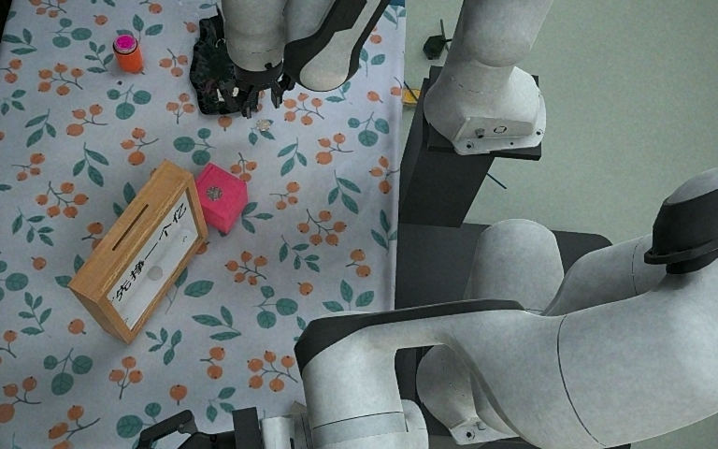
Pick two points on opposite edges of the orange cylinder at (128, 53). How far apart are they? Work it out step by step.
Real size: about 6.7 cm
Edge pixels: (122, 34), (134, 70)
Apparent size = sqrt((134 - 122)^2 + (70 - 34)^2) = 38 px
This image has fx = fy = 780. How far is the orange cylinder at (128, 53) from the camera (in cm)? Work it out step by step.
Distance from the camera = focal length * real size / apparent size = 780 * 6.7 / 38 = 137.5 cm
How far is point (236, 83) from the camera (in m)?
1.211
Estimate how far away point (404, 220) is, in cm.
172.3
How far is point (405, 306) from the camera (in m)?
1.869
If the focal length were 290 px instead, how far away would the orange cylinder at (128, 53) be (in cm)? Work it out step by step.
Distance from the camera = focal length * real size / apparent size = 290 * 6.7 / 38 = 51.1 cm
